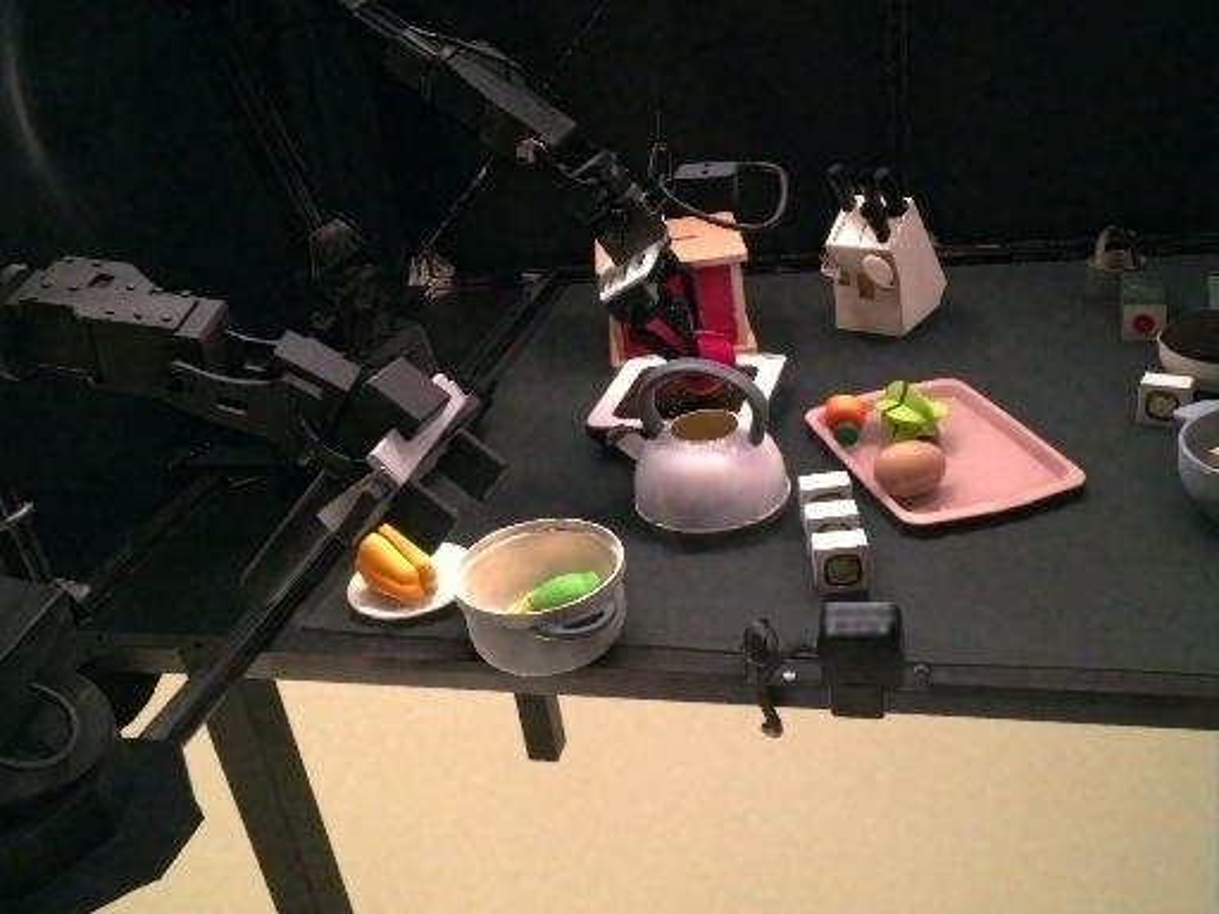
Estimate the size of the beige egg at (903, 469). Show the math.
True span: about 5.3 cm
Opposite edges: (874, 475), (944, 461)
Apparent span = sqrt((944 - 874)^2 + (475 - 461)^2) = 71 px
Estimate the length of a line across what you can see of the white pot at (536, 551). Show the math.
True span: about 11.0 cm
Opposite edges: (455, 597), (623, 597)
Apparent span = 623 - 455 = 168 px
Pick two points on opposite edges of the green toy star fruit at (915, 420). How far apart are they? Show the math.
True span: about 6.0 cm
Opposite edges: (878, 401), (940, 434)
Apparent span = sqrt((940 - 878)^2 + (434 - 401)^2) = 70 px
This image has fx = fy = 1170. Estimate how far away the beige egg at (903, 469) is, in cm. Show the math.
Depth = focal length * true span / apparent span = 1170 * 5.3 / 71 = 87.3 cm
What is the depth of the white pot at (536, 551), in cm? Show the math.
Depth = focal length * true span / apparent span = 1170 * 11.0 / 168 = 76.6 cm
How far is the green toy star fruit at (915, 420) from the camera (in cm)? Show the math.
Depth = focal length * true span / apparent span = 1170 * 6.0 / 70 = 100.3 cm
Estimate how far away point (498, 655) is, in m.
0.761
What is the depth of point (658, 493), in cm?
88.5
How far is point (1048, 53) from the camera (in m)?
1.225
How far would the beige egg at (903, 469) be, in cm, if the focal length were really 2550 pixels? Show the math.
Depth = focal length * true span / apparent span = 2550 * 5.3 / 71 = 190.4 cm
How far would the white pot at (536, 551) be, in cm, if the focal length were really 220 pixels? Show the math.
Depth = focal length * true span / apparent span = 220 * 11.0 / 168 = 14.4 cm
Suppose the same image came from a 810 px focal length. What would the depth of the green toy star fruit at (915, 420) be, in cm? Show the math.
Depth = focal length * true span / apparent span = 810 * 6.0 / 70 = 69.4 cm
